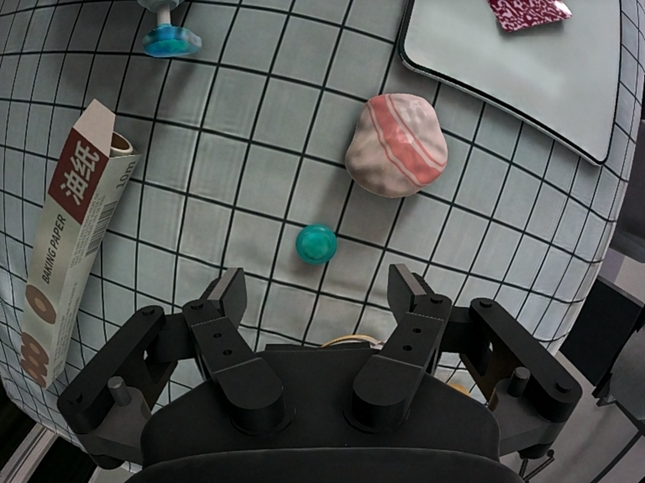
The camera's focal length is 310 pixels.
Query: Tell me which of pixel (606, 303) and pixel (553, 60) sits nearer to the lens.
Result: pixel (553, 60)
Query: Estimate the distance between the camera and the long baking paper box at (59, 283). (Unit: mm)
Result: 181 mm
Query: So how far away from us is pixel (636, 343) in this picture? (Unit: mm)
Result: 261 mm
